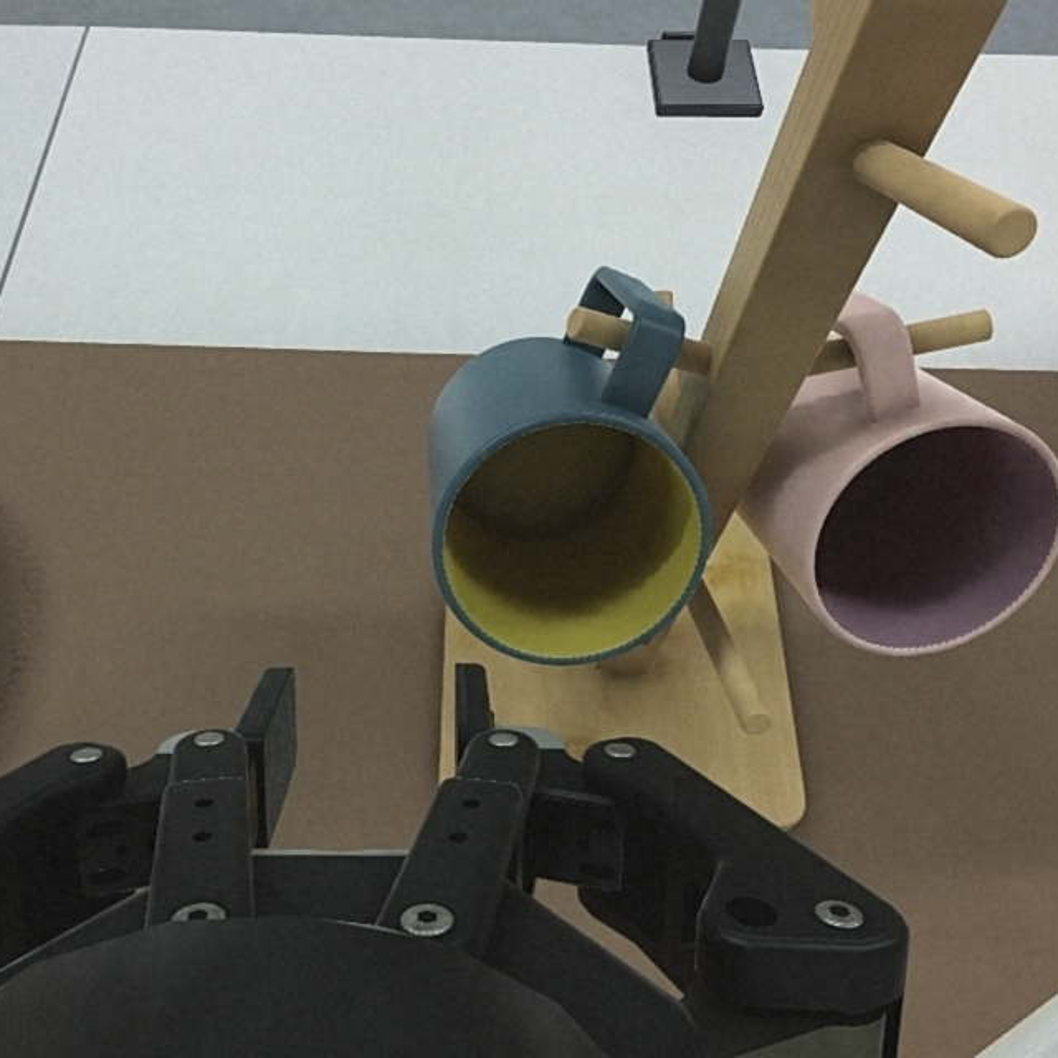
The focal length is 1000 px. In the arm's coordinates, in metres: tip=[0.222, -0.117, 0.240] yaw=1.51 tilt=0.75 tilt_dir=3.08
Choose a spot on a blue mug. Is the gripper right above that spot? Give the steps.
Blue mug: at (589, 543)
Going straight down, the gripper lands at: (412, 917)
Error right in the picture: about 0.068 m
Error up in the picture: about 0.104 m
Picture right, in the arm's axes = (cos(yaw), sin(yaw)) = (cos(1.51), sin(1.51)) = (0.061, 0.998)
Picture up, in the arm's axes = (-sin(yaw), cos(yaw)) = (-0.998, 0.061)
Move = error right * picture right + error up * picture up = 0.068 * (0.061, 0.998) + 0.104 * (-0.998, 0.061) = (-0.100, 0.074) m
New position = tip + move = (0.222, -0.117) + (-0.100, 0.074) = (0.122, -0.043) m
Distance to move = sqrt((-0.100)^2 + 0.074^2) = 0.124 m
Lined up (within 0.02 m)? 0.124 >= 0.02, so no
